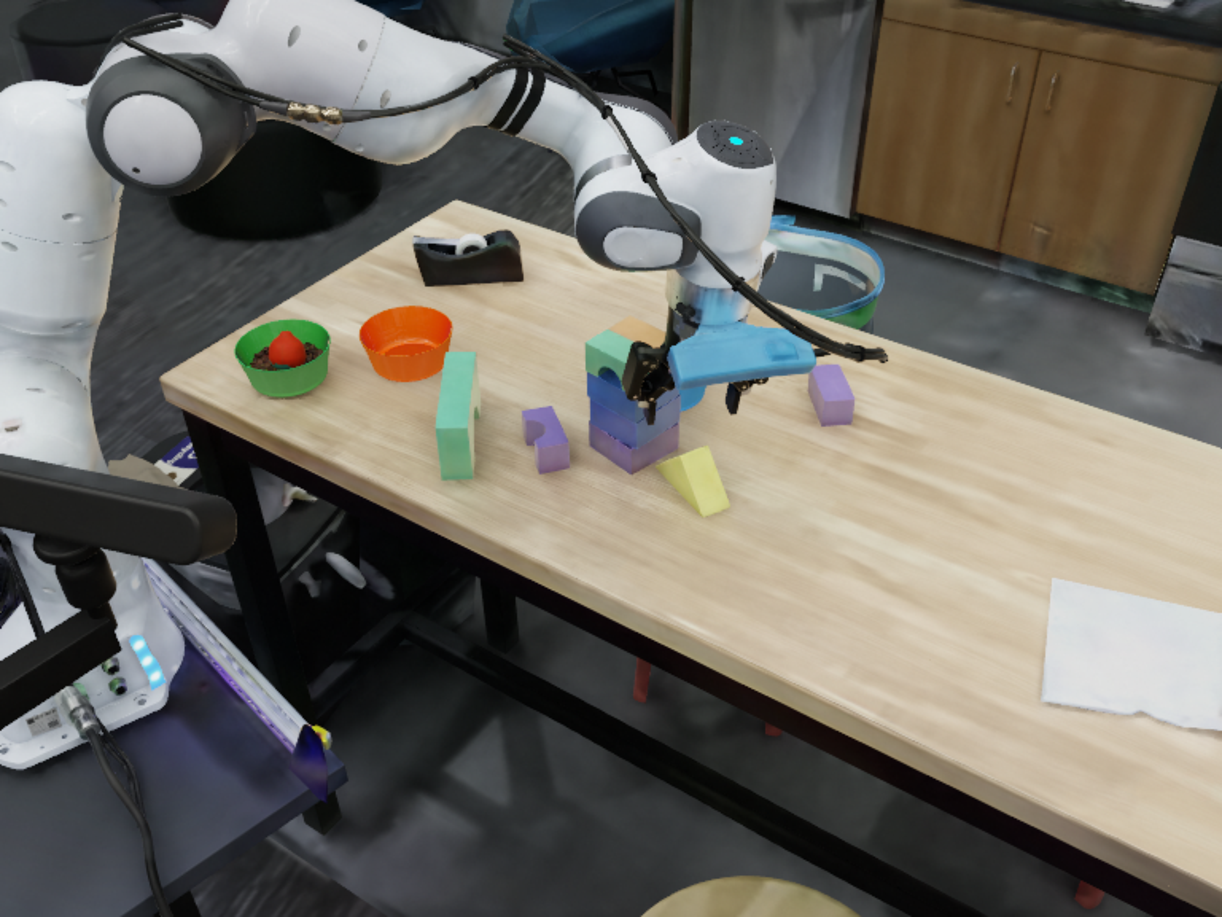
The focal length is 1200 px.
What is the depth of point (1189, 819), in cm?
101.8
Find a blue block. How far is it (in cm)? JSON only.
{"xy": [642, 429], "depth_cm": 134.7}
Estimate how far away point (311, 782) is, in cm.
112.3
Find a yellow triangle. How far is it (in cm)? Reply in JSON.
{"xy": [704, 486], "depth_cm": 132.9}
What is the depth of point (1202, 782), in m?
1.05
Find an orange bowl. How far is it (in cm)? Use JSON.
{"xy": [385, 335], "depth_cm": 158.5}
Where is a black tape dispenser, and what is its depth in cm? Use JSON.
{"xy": [502, 255], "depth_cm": 169.3}
